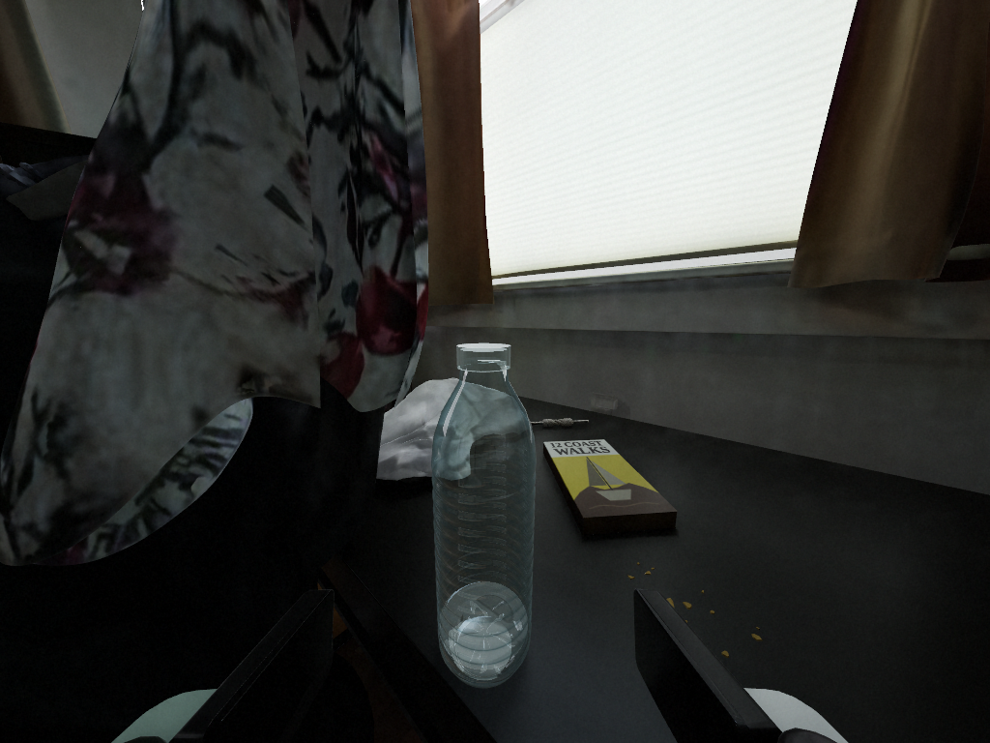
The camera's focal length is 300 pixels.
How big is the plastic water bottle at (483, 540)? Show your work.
True size ≈ 17.8 cm
Opposite edges: (483, 372), (483, 687)
Apparent size = 687 - 372 = 315 px
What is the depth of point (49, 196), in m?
0.215
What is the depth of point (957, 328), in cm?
54.7
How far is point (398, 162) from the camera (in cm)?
14.4
